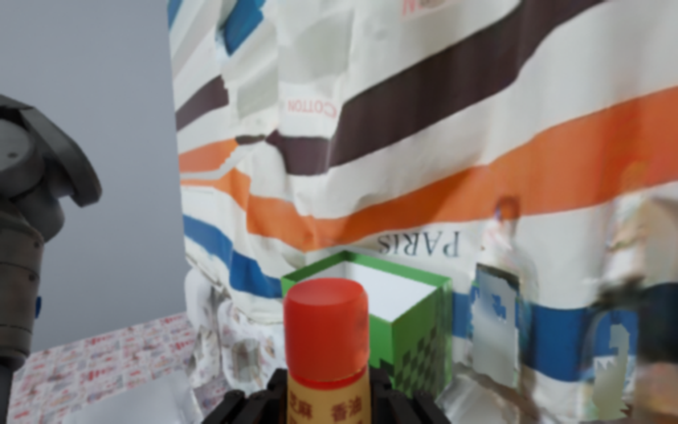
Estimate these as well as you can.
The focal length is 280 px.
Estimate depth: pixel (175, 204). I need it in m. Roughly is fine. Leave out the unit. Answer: 1.6
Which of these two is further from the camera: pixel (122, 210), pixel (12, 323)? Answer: pixel (122, 210)
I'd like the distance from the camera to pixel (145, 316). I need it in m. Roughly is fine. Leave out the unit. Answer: 1.6
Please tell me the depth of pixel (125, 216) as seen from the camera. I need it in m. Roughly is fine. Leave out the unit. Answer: 1.5
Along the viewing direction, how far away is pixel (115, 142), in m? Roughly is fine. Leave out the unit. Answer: 1.4
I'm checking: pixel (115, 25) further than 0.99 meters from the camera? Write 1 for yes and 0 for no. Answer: 1
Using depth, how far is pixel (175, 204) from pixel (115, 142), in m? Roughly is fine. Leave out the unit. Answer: 0.4
